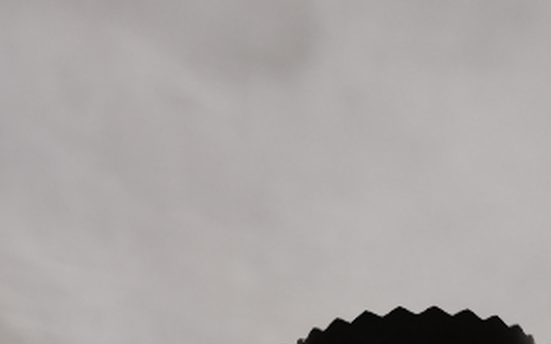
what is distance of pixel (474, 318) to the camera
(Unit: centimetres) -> About 10.8 cm.
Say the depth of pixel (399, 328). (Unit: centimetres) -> About 10.7 cm.
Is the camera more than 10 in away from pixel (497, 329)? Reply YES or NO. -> NO.
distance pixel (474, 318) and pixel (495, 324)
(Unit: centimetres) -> About 0.3 cm.
